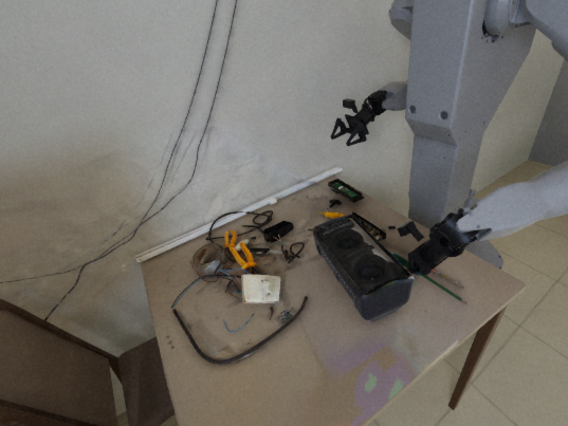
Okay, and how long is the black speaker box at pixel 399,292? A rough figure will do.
32 centimeters
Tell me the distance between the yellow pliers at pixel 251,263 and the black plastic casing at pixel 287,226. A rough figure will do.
21 centimeters
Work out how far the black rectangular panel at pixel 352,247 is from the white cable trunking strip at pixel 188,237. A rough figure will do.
66 centimeters
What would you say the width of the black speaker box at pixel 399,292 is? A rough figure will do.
15 centimeters
